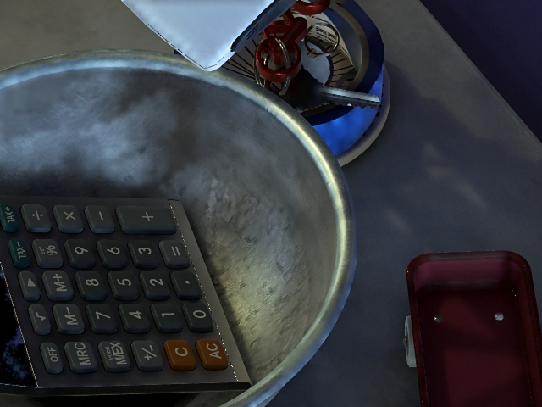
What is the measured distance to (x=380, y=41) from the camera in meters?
0.865

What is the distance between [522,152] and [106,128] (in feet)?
0.623

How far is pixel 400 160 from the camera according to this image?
86.4 cm

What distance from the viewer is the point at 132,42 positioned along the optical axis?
91.1 centimetres

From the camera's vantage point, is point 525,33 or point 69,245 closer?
point 69,245

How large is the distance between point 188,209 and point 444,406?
0.148 m

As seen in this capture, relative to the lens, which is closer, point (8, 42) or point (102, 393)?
point (102, 393)

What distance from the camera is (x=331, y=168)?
758 millimetres

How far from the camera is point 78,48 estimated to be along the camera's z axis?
2.981 ft

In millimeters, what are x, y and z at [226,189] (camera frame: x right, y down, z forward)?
(-19, -6, 813)

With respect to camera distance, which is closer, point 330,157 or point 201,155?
point 330,157

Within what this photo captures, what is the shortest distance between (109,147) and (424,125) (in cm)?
15.0

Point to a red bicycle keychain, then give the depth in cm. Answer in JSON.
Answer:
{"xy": [282, 66], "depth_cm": 84.6}

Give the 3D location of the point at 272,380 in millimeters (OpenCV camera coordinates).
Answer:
(0, 64, 693)

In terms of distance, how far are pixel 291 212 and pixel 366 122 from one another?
8.7 centimetres

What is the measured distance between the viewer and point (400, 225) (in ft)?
2.754

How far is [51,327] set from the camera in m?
0.739

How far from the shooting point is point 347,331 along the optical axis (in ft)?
2.635
